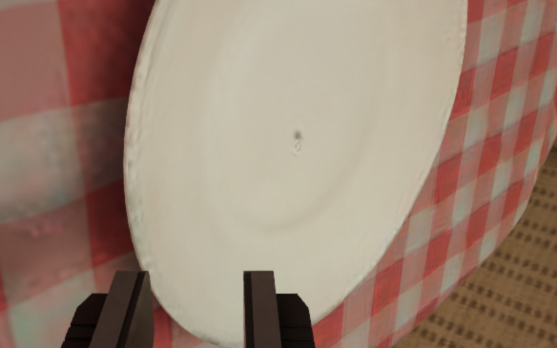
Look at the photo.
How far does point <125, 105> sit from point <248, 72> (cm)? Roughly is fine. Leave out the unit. 5
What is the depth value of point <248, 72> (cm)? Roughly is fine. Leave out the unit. 23
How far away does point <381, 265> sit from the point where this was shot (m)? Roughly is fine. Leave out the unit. 0.39
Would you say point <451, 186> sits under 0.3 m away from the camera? No.
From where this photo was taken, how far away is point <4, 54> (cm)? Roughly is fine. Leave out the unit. 17
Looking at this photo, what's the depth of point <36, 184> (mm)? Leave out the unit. 188
